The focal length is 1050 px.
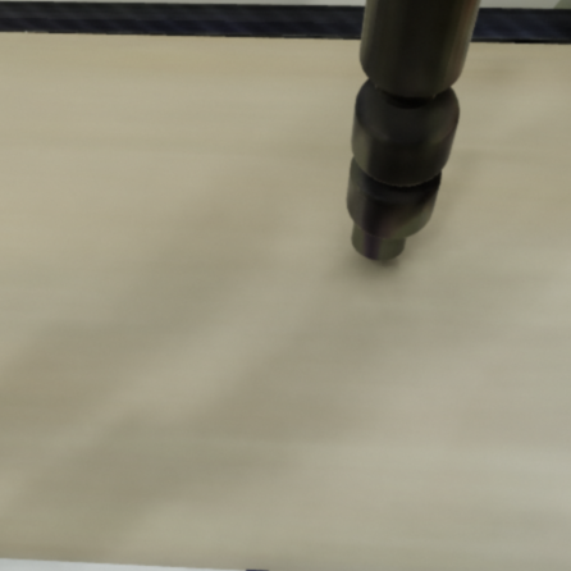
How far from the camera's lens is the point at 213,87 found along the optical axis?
1.061 feet

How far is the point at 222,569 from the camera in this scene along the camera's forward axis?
0.659 feet

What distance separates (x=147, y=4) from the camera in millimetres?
397

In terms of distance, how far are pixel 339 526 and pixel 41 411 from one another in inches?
2.80

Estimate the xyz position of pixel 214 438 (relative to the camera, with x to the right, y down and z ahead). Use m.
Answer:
(-0.015, 0.033, 0.224)

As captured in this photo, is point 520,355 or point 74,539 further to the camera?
point 520,355

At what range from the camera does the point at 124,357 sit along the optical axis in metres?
0.241

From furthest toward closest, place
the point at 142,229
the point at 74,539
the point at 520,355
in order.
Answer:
the point at 142,229 → the point at 520,355 → the point at 74,539

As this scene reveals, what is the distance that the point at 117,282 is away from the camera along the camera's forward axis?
260 mm

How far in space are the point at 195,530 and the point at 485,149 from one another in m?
0.149

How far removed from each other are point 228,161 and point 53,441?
105 millimetres

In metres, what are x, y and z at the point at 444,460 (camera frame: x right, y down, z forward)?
(0.034, 0.037, 0.221)

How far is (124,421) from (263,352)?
37 mm

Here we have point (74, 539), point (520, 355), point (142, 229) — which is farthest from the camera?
point (142, 229)

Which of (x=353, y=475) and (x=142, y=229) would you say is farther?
(x=142, y=229)

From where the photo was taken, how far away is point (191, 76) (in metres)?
0.328

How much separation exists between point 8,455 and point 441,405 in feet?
0.311

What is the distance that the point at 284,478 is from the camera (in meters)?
0.217

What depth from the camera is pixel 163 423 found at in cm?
22.7

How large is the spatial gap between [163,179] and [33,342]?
0.220ft

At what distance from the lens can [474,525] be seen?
0.209m

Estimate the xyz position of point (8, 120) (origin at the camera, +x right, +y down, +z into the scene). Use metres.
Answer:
(-0.081, -0.048, 0.310)
